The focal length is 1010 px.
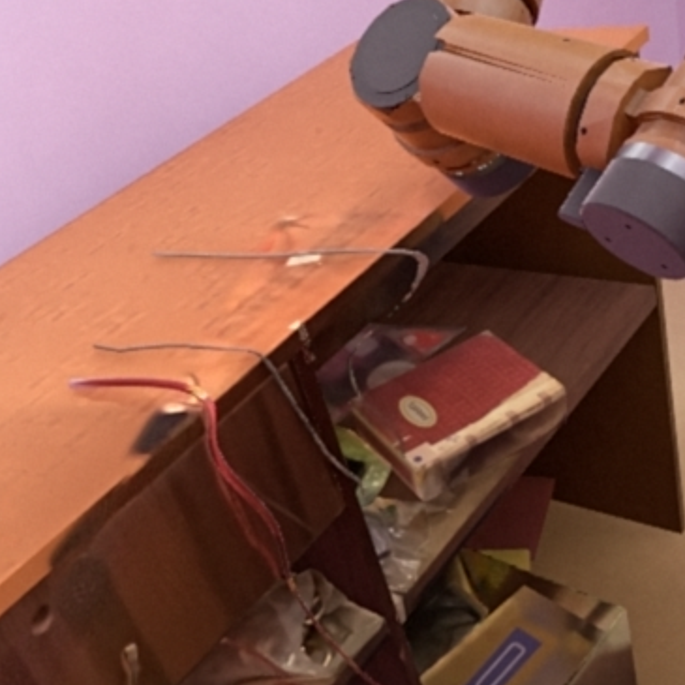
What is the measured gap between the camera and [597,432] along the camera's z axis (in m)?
1.69

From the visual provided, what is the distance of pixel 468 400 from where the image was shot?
3.817ft

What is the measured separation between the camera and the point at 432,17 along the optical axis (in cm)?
76.4

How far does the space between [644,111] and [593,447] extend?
118.5 centimetres

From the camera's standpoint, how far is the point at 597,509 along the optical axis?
70.61 inches

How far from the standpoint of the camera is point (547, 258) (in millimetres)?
1546

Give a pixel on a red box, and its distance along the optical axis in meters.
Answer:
(436, 440), 1.120 meters

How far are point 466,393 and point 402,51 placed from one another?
500 mm

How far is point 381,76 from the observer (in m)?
0.78

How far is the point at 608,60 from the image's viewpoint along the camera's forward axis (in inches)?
25.28

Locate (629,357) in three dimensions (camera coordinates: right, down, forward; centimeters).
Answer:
(44.9, 2.4, 155.3)

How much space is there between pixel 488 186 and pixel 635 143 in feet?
0.89

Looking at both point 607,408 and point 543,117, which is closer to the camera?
point 543,117

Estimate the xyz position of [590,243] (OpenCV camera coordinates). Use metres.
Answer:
(0.366, -0.145, 1.480)

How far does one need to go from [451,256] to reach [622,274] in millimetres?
305

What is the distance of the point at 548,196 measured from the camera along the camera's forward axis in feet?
4.86
